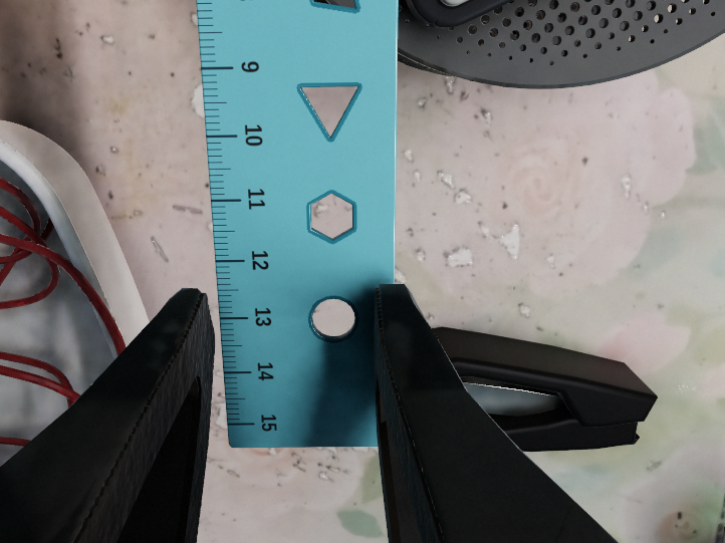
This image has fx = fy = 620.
[request] How far does the hand have to reach forward to get level with the red cable at (24,251)?
[reply] roughly 118 millimetres
[request] Estimate how far the red cable at (24,251) sits to the left or right of the gripper tips.
[reply] 124 millimetres to the left
